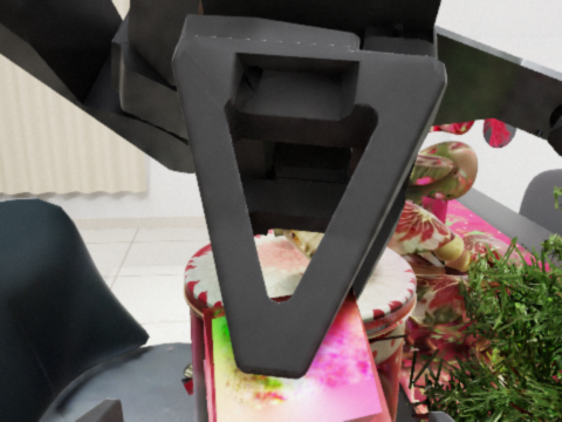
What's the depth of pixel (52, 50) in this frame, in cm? 37.3
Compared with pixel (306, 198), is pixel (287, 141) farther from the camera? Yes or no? no
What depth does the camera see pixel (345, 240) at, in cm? 11.4
